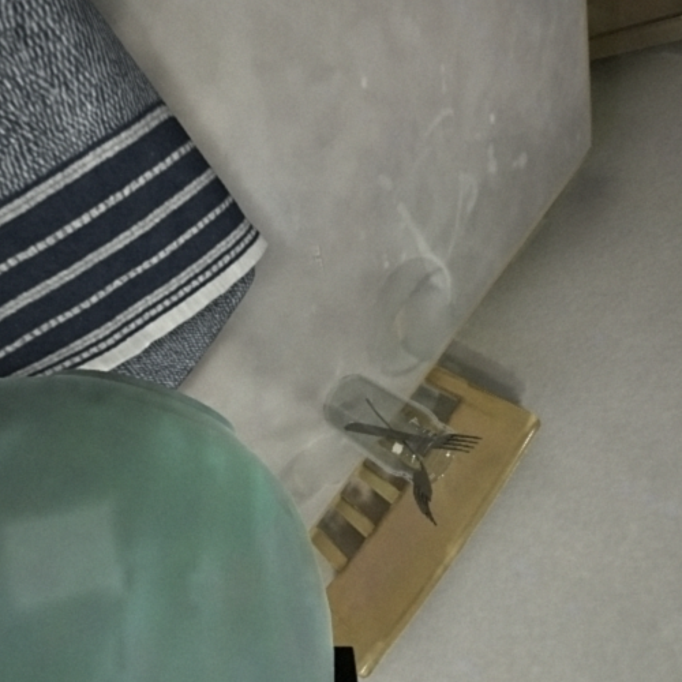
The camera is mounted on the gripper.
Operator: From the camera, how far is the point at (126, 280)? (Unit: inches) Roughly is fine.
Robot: Around 9 in.
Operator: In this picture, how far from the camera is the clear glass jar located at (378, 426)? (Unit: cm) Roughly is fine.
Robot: Around 37 cm.
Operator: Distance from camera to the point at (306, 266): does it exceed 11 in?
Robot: Yep.
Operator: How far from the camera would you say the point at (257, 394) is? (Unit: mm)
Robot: Around 370 mm.
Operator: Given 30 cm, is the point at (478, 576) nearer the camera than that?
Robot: Nope.
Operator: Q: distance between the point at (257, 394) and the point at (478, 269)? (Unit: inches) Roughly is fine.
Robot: Around 15 in.
